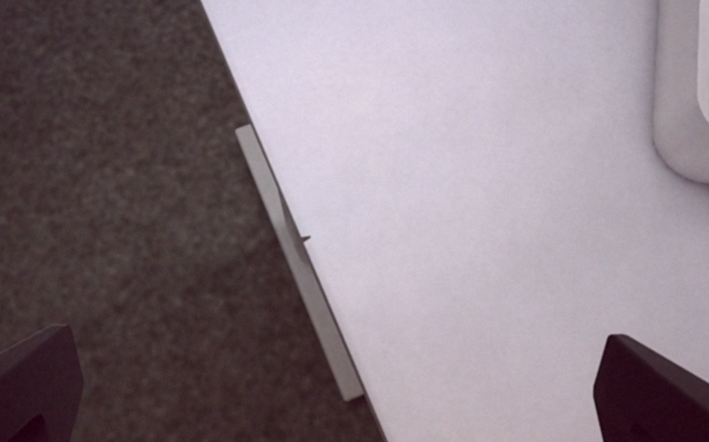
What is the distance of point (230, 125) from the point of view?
3.062 feet

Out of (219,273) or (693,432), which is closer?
(693,432)

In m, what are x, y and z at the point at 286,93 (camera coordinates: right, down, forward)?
(-0.025, -0.046, 0.240)

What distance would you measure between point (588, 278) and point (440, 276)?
4.9cm

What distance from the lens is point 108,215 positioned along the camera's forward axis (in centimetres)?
89.1

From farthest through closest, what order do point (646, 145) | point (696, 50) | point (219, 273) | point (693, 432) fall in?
point (219, 273), point (646, 145), point (696, 50), point (693, 432)

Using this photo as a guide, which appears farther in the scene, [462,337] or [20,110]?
[20,110]

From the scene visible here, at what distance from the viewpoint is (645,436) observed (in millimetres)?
104

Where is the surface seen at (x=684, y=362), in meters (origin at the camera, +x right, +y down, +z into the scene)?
(0.106, 0.046, 0.218)

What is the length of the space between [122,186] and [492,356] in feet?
2.555

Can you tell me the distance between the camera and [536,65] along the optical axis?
0.810 feet

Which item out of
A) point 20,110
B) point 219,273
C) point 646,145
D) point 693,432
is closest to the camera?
point 693,432

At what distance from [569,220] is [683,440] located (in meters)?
0.147

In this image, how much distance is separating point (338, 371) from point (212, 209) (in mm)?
273

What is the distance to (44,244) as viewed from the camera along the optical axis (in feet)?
2.875

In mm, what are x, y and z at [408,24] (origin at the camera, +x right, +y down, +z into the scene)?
(20, -73, 250)

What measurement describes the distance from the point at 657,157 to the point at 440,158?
7.7 centimetres

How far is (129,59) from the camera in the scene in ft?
3.141

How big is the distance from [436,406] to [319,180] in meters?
0.084

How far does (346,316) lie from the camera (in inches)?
8.60

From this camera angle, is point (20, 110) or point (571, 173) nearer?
point (571, 173)

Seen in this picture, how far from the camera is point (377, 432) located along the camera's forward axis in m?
0.823

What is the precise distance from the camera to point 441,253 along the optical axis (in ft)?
0.739
